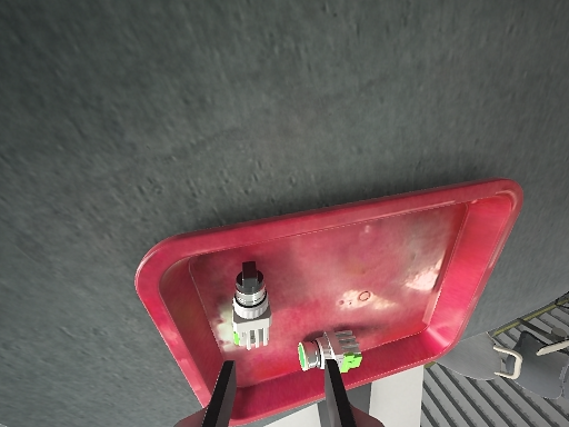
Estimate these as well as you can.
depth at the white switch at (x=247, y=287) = 15cm
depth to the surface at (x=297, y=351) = 24cm
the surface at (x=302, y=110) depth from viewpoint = 13cm
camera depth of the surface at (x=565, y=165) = 21cm
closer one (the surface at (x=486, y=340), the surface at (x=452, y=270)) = the surface at (x=452, y=270)
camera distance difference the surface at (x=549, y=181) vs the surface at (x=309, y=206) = 5cm
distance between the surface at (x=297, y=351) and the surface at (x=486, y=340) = 75cm
